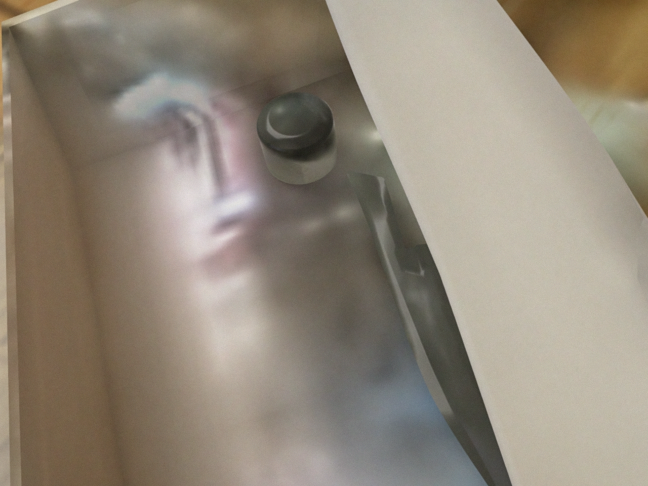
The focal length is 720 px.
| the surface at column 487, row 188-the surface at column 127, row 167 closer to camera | the surface at column 487, row 188 |
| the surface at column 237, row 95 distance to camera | 22.6 cm |
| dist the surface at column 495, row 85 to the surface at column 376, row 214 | 6.2 cm |
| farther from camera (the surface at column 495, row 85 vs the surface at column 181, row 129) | the surface at column 181, row 129 |
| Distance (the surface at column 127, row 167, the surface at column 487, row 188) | 13.1 cm |
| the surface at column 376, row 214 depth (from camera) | 19.2 cm |
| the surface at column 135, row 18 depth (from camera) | 20.1 cm |
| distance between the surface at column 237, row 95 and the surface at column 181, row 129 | 2.0 cm |
